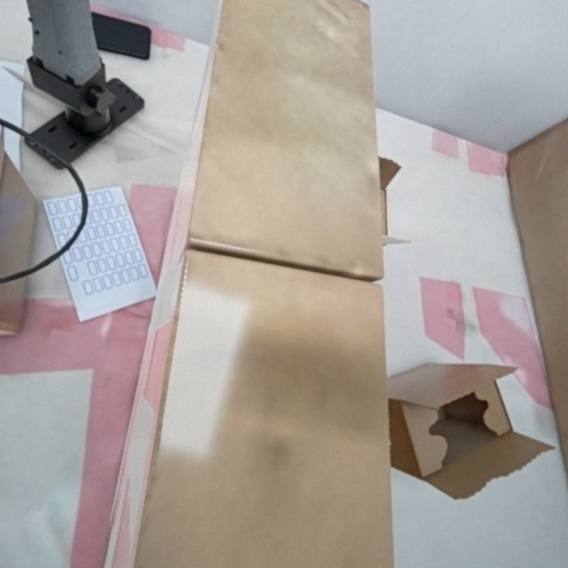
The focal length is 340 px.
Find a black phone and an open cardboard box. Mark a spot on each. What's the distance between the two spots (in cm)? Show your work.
Black phone: at (127, 33), depth ≈ 65.4 cm
Open cardboard box: at (474, 437), depth ≈ 55.8 cm
Gap across the image ≈ 94.9 cm
Depth gap = 65.4 - 55.8 = 9.6 cm
Straight-line distance = sqrt(gap across the image^2 + depth gap^2) = sqrt(94.9^2 + 9.6^2) = 95.4 cm
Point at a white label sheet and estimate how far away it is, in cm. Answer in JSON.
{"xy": [97, 272], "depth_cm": 52.1}
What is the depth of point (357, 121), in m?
0.215
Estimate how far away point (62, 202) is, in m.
0.532
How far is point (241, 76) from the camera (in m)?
0.191
